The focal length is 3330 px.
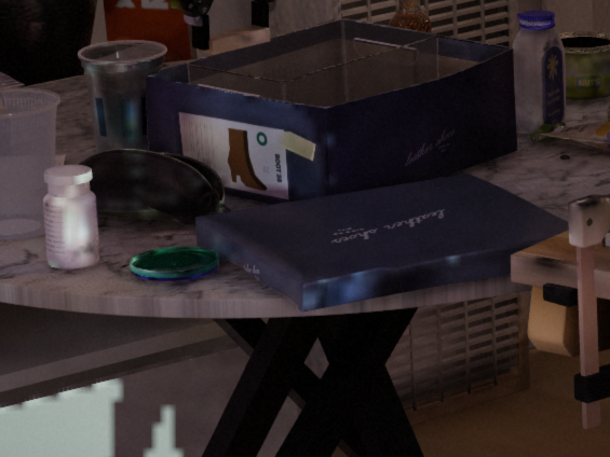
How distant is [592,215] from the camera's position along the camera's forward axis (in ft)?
9.984

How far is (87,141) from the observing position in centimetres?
381.6

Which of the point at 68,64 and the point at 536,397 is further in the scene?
the point at 536,397

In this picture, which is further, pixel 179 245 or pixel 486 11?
pixel 486 11

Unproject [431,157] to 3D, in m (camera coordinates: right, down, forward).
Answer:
(0.135, -0.076, 3.556)

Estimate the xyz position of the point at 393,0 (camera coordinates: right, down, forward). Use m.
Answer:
(0.130, -0.335, 4.872)

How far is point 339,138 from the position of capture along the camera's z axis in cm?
344.6

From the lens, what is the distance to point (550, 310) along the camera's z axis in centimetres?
311.8

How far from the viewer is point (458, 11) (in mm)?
4952

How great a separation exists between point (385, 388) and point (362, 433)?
0.059m

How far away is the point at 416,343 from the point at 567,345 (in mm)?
1941

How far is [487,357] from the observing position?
512.6cm

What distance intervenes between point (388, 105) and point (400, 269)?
1.166 ft

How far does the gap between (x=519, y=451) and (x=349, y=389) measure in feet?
4.125

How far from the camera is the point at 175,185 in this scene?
11.196ft

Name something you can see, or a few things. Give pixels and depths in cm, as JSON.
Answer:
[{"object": "white bottle", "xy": [70, 213], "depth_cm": 330.4}, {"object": "blue box cover", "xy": [404, 219], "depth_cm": 333.2}, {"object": "translucent plastic deli cup", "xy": [12, 135], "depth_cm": 339.5}]

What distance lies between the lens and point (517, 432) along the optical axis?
5.000 m

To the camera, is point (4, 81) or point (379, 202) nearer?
point (379, 202)
